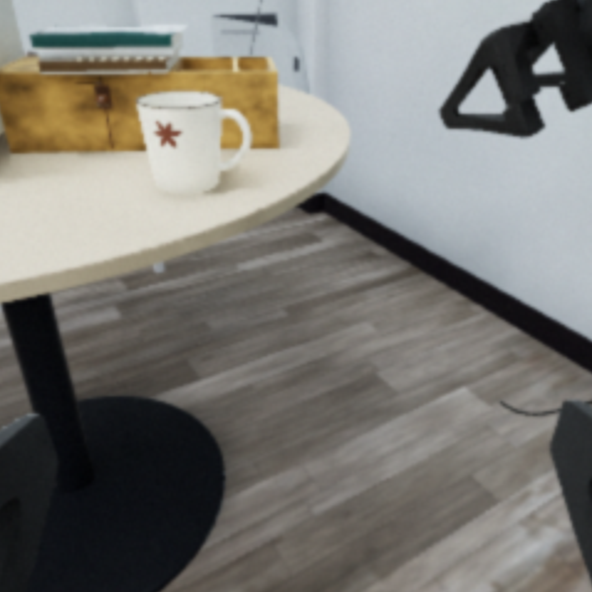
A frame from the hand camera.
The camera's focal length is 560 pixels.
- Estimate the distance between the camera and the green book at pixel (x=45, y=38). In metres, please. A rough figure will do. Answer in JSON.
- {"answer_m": 0.60}
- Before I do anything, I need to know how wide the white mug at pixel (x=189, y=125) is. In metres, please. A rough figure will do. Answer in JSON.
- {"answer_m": 0.10}
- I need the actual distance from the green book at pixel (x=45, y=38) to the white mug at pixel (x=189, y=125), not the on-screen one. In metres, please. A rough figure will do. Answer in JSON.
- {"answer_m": 0.23}
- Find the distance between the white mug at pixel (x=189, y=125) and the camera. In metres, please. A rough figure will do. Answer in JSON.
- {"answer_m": 0.51}
